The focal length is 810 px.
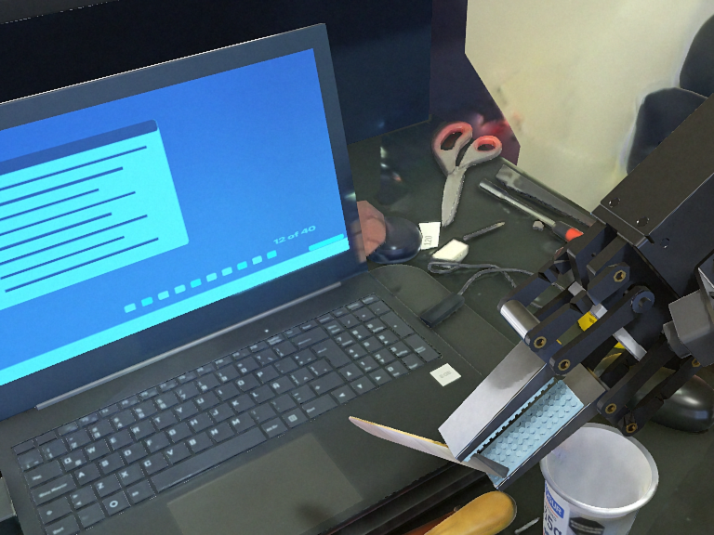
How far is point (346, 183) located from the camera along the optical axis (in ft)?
2.502

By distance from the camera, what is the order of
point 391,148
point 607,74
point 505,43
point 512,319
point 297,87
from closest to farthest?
point 512,319, point 297,87, point 391,148, point 505,43, point 607,74

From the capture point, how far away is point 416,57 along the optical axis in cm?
107.8

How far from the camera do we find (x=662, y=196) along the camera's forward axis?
14.12 inches

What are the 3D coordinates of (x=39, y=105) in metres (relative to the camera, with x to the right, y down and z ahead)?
(-0.236, -0.121, 0.605)

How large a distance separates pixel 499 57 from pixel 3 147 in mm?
1007

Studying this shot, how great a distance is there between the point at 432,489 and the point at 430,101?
727 millimetres

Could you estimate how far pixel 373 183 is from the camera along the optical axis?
1011 millimetres

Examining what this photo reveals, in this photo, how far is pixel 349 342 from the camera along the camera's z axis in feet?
2.374

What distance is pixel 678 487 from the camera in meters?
0.634

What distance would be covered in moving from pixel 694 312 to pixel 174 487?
404 mm

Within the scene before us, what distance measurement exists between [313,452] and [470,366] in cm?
16.0

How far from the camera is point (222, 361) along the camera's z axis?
0.707 m

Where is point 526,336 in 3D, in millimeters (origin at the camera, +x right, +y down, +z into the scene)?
(76, 31, 366)

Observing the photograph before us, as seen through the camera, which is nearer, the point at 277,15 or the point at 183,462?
the point at 183,462

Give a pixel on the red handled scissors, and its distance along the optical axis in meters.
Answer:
(447, 207), 0.952 meters

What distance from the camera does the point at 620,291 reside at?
0.370 m

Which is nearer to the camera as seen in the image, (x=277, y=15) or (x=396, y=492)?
(x=396, y=492)

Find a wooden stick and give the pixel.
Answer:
[420, 445]
